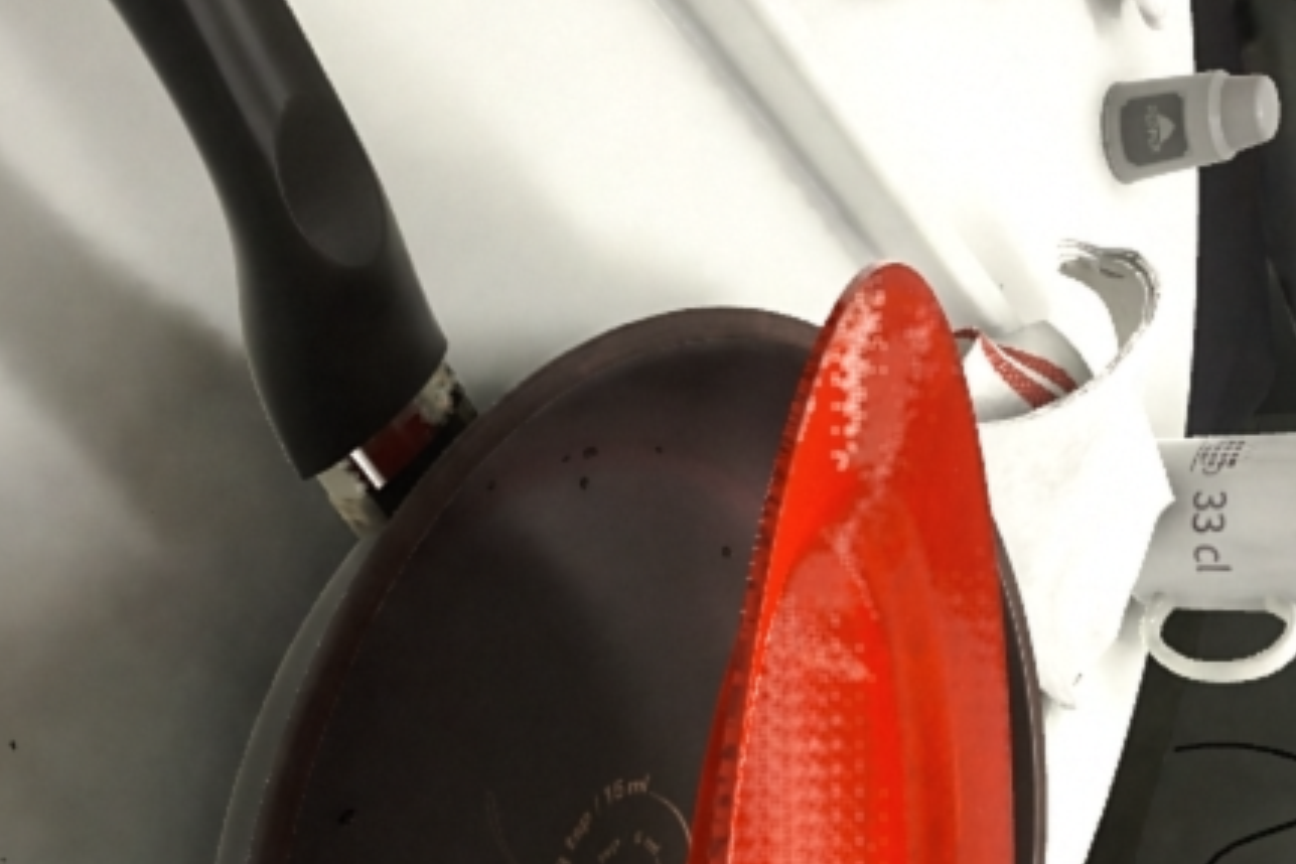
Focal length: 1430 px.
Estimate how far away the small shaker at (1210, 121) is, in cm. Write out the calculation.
Real size ≈ 7.6 cm
Opposite edges: (1101, 135), (1277, 113)
Size in the image = √((1277 - 1101)² + (135 - 113)²) = 177 px
Distance from the camera = focal length × real size / size in the image = 1430 × 7.6 / 177 = 61.4 cm
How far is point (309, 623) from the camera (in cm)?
29.8
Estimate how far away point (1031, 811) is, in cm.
49.6
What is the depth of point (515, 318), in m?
0.378
